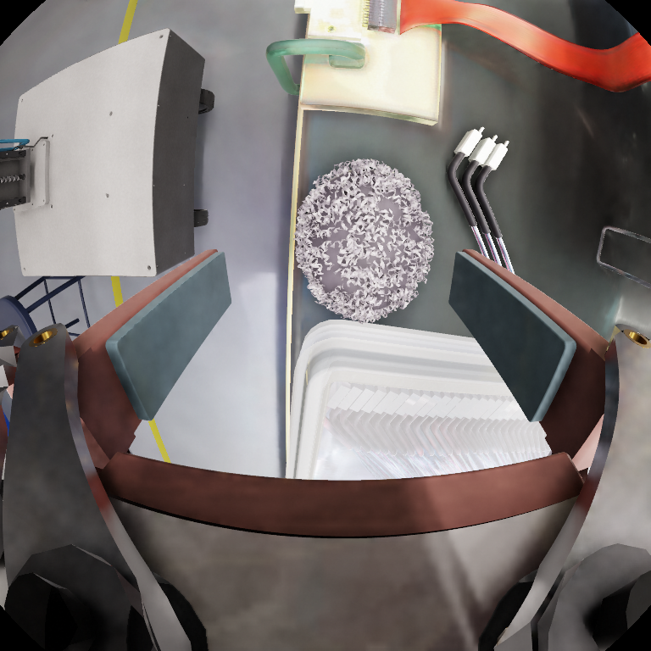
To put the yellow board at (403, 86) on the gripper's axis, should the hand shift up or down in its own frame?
up
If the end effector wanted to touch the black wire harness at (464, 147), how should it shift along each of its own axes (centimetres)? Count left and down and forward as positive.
[-7.2, -5.7, 6.4]
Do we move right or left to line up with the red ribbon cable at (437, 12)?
right
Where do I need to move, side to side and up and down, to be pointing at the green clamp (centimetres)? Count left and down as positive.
[-0.7, -10.5]
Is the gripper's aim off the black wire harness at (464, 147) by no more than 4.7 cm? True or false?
false
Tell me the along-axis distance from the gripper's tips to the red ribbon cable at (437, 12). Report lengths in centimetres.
5.9
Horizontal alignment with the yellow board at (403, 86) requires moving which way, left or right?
right
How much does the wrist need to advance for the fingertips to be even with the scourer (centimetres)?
4.2
